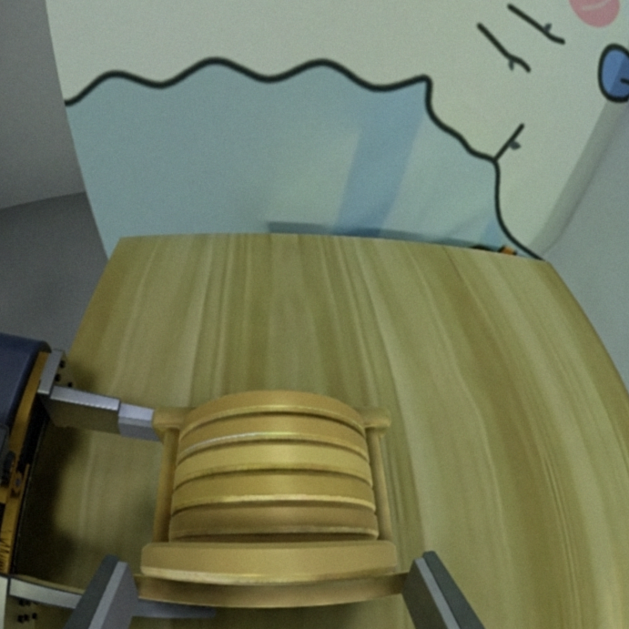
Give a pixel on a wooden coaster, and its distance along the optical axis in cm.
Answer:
(261, 400), 10.9 cm

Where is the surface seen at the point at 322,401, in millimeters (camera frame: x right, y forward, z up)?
(3, 114, -29)

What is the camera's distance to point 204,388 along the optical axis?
0.218 m

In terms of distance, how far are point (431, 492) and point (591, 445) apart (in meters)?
0.167

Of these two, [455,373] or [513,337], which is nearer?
[455,373]

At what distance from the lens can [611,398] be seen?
0.841 ft

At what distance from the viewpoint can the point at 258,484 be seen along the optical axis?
89mm

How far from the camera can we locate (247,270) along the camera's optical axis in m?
0.304

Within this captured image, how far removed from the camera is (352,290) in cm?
30.1

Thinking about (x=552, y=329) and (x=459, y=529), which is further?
(x=552, y=329)

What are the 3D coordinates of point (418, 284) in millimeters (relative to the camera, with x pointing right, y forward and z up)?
(97, 319, 29)

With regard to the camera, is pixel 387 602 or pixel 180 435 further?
pixel 387 602

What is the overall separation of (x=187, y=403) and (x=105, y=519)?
0.297 ft

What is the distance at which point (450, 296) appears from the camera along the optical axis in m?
0.315

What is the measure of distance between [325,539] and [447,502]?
4.89 inches

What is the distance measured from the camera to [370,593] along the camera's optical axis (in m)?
0.090

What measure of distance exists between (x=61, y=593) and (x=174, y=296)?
23.2cm

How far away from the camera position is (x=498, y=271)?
359mm
